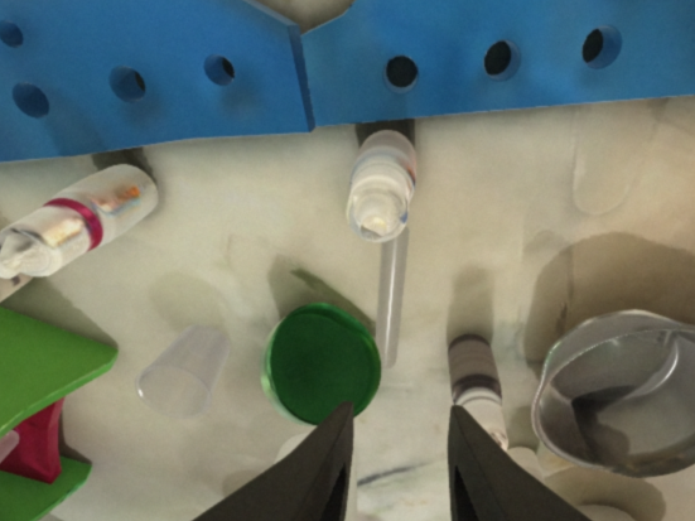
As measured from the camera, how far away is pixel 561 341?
160 millimetres

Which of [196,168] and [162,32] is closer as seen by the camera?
[162,32]

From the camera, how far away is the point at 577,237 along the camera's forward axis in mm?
168

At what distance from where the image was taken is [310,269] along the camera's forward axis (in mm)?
195

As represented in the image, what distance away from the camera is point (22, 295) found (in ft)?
0.74

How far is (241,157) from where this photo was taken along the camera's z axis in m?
0.17

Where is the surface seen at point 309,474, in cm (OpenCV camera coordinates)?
(-0.6, 3.5, 6.9)

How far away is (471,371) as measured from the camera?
0.18 m

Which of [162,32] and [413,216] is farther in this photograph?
[413,216]

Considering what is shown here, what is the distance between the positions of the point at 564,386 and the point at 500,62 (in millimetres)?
161

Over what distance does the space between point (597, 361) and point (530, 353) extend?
33 millimetres

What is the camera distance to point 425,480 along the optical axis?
0.855 ft

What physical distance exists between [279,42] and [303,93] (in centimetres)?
1.6

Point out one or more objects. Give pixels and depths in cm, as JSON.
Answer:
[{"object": "translucent plastic test tube", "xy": [384, 336], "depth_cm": 19.4}, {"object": "white dropper bottle", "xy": [107, 197], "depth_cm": 15.9}, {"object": "steel bowl", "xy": [614, 421], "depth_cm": 20.4}, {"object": "small clear cup", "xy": [158, 385], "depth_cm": 20.6}, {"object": "green funnel", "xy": [317, 367], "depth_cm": 21.3}]

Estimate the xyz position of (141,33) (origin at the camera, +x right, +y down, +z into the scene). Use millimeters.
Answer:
(-62, -70, 142)

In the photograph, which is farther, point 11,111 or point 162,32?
point 11,111

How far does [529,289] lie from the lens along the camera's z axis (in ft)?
0.60

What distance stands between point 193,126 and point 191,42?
0.03 metres
